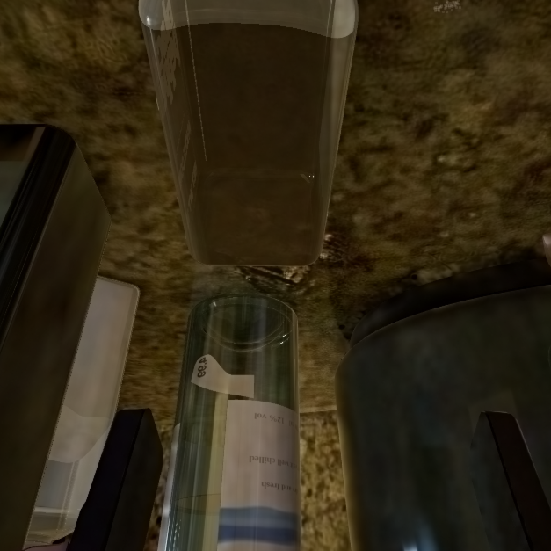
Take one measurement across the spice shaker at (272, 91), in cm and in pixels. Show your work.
Actual span ≈ 5.2 cm
Endpoints: (154, 87), (346, 94)
Span in pixels = sqrt((346 - 154)^2 + (94 - 87)^2) = 192 px
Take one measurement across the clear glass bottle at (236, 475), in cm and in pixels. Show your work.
Actual span ≈ 7.3 cm
Endpoints: (167, 475), (300, 475)
Span in pixels = 300 - 167 = 133 px
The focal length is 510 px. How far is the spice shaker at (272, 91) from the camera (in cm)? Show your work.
Distance = focal length * actual span / span in pixels = 510 * 5.2 / 192 = 13.8 cm
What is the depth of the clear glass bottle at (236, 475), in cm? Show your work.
Distance = focal length * actual span / span in pixels = 510 * 7.3 / 133 = 28.0 cm
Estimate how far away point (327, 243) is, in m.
0.288
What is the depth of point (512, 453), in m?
0.101
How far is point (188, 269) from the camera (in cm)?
30.6
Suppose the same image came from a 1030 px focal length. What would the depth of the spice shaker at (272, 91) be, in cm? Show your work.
Distance = focal length * actual span / span in pixels = 1030 * 5.2 / 192 = 27.9 cm
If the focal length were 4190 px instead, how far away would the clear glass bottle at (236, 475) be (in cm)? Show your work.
Distance = focal length * actual span / span in pixels = 4190 * 7.3 / 133 = 230.0 cm
